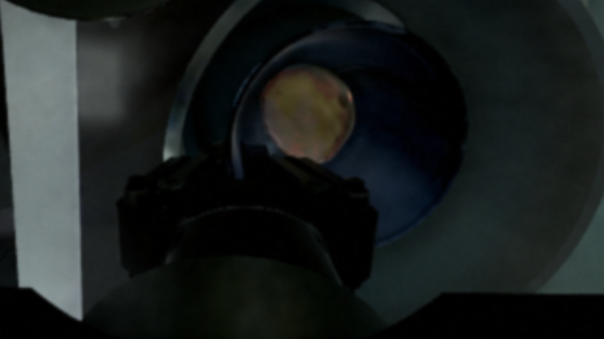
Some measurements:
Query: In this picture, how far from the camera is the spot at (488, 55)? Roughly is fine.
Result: The spot at (488, 55) appears at a camera distance of 29 centimetres.
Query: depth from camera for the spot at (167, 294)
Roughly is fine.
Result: Measured from the camera, the spot at (167, 294) is 5 centimetres away.
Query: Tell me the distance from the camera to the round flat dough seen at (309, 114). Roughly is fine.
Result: Looking through the camera, the round flat dough seen at (309, 114) is about 31 centimetres away.
